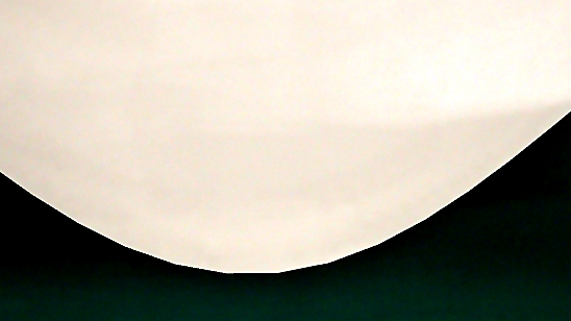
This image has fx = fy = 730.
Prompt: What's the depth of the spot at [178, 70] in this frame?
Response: about 0.071 meters

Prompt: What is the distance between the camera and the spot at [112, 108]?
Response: about 0.072 meters

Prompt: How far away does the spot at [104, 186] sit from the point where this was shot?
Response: about 0.076 meters

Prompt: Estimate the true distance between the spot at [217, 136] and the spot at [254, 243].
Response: about 0.014 meters

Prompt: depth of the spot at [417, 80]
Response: about 0.072 meters

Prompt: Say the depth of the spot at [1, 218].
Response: about 0.089 meters

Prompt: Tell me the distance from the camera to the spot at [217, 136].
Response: about 0.073 meters

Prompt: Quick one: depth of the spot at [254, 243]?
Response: about 0.080 meters

